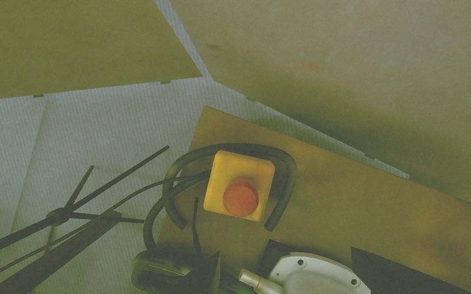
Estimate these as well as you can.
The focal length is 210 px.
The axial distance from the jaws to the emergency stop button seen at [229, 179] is 11.2 cm.
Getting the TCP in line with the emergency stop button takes 3.8 cm to the left and 4.1 cm up.
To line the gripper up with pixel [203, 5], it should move 7.4 cm to the left and 27.4 cm up.
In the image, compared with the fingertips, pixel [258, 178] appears higher.
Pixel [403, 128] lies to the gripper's right.
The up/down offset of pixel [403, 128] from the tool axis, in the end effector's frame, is 12.7 cm up.
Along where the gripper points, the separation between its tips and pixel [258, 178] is 11.3 cm.
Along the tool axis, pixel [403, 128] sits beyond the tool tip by 25.9 cm.
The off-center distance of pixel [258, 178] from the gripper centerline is 0.4 cm to the left.
